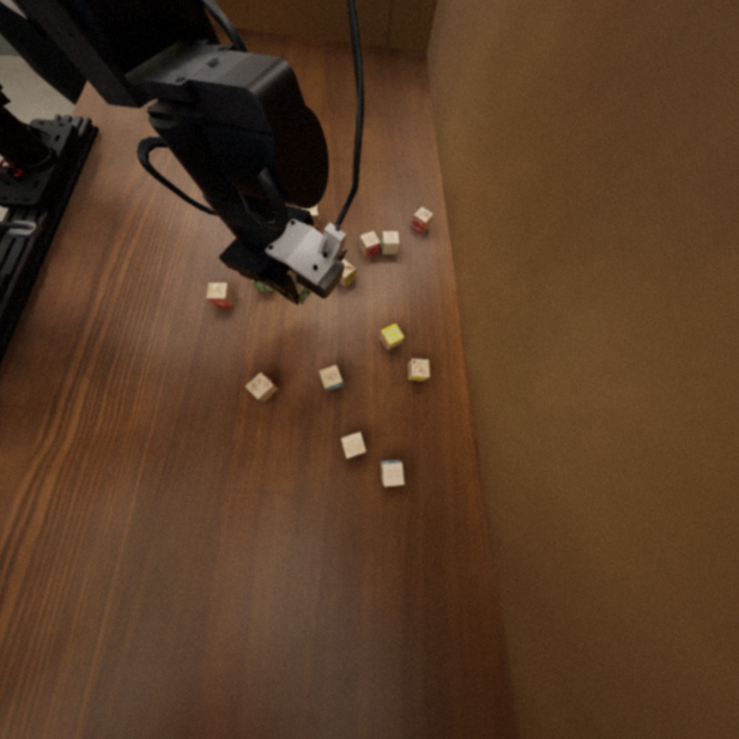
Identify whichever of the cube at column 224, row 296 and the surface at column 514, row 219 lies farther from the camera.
the cube at column 224, row 296
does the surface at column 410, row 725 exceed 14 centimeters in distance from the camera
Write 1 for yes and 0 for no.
1
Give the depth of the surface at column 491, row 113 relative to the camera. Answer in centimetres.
32.6 centimeters
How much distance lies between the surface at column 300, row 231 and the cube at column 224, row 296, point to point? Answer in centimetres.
21.4 centimeters
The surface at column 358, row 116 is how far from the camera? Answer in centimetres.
15.9 centimeters
